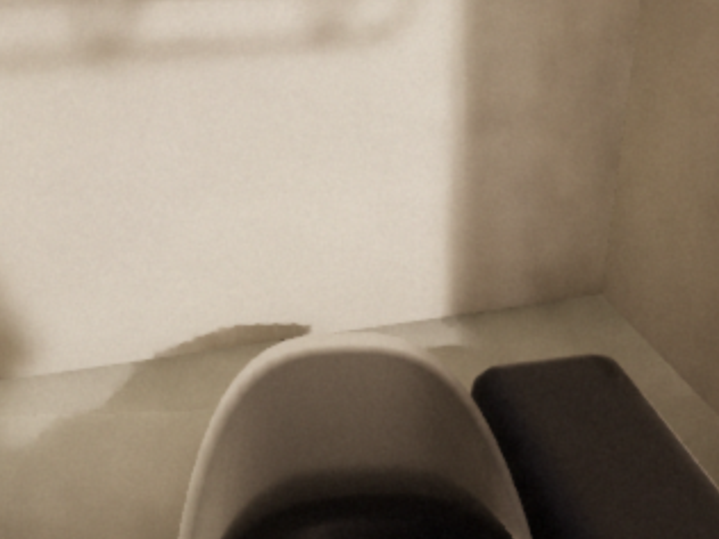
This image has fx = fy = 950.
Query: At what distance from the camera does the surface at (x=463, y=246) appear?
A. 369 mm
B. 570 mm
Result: A
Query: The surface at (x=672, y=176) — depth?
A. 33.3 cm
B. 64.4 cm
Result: A
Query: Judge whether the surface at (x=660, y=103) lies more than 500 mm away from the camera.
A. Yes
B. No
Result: B
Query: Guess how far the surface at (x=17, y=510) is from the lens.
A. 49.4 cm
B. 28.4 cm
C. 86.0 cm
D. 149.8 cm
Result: B
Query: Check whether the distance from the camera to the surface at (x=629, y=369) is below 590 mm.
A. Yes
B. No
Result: A
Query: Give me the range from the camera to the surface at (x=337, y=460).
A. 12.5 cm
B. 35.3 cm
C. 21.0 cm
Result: C
